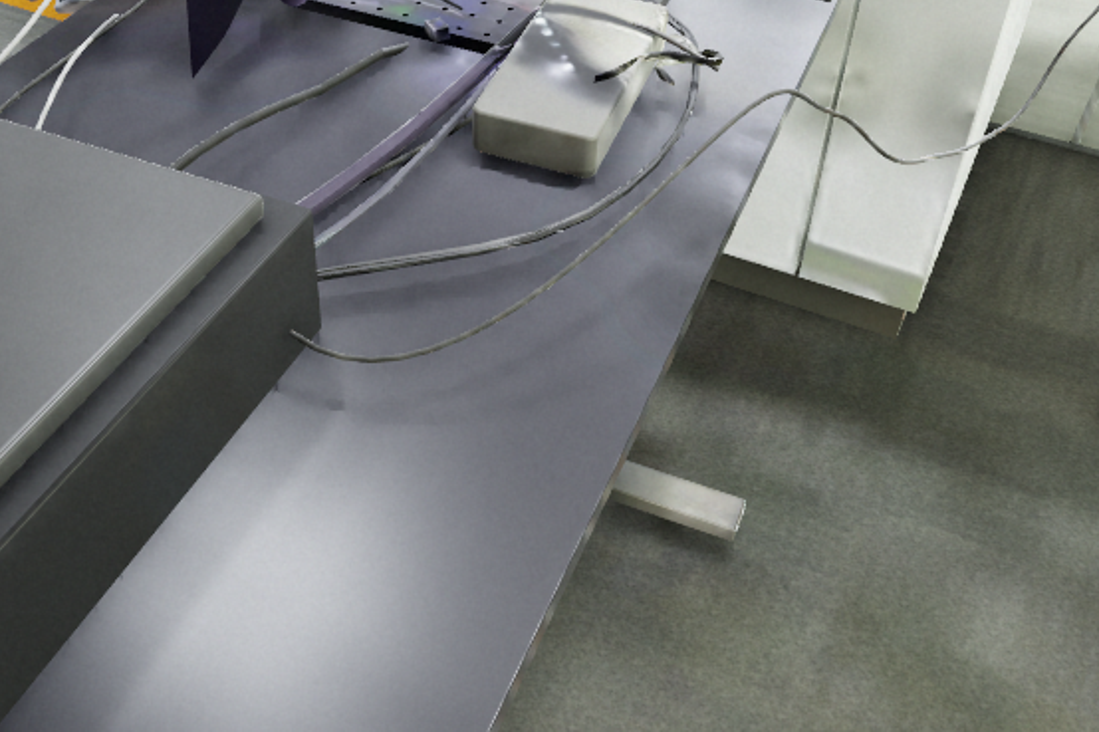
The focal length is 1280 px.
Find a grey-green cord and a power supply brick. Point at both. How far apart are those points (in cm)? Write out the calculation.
Grey-green cord: pixel (298, 100), depth ≈ 97.2 cm
Power supply brick: pixel (592, 34), depth ≈ 100.4 cm
Gap across the image ≈ 23.3 cm
Depth gap = 100.4 - 97.2 = 3.2 cm
Straight-line distance = √(gap across the image² + depth gap²) = √(23.3² + 3.2²) = 23.5 cm
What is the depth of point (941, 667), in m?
1.74
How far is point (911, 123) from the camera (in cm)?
195.0
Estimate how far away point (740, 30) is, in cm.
111.8
